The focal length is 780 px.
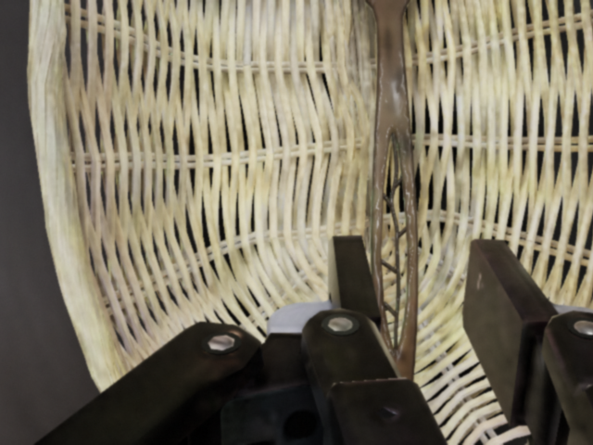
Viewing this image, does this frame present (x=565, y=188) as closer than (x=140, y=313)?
No

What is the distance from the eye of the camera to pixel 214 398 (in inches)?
4.26

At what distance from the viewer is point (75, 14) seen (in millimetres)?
177

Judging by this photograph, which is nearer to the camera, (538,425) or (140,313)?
(538,425)

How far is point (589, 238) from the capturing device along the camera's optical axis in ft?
0.80

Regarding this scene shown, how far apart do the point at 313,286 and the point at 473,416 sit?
5.7cm

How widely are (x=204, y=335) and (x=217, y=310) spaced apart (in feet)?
0.32

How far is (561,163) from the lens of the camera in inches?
8.63

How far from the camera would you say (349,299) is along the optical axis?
136 millimetres

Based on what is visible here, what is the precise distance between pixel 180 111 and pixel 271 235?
0.143 feet

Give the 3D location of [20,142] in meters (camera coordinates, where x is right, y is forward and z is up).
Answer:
(-0.081, 0.228, 0.024)

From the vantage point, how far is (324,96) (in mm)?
227

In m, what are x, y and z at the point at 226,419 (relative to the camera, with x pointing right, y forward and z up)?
(-0.010, 0.114, -0.029)

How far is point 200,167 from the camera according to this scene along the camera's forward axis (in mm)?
221

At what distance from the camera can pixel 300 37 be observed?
0.23 metres

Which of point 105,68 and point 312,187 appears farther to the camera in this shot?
point 312,187

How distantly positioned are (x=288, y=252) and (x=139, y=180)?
54 millimetres
